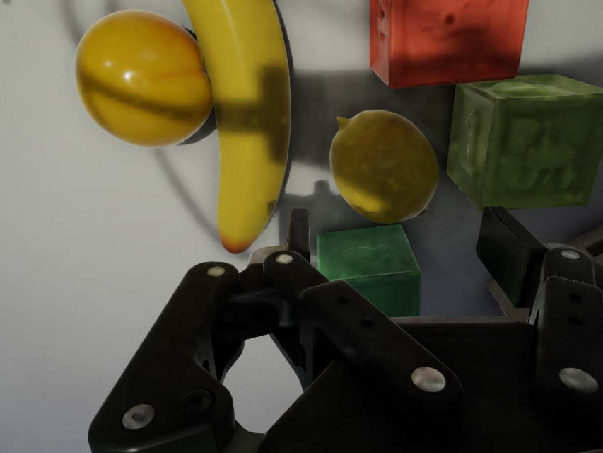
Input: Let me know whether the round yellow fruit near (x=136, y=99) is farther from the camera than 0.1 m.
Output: yep
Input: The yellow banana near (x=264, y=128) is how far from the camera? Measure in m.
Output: 0.202
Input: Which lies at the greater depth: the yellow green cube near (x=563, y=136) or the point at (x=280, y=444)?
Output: yellow green cube near (x=563, y=136)
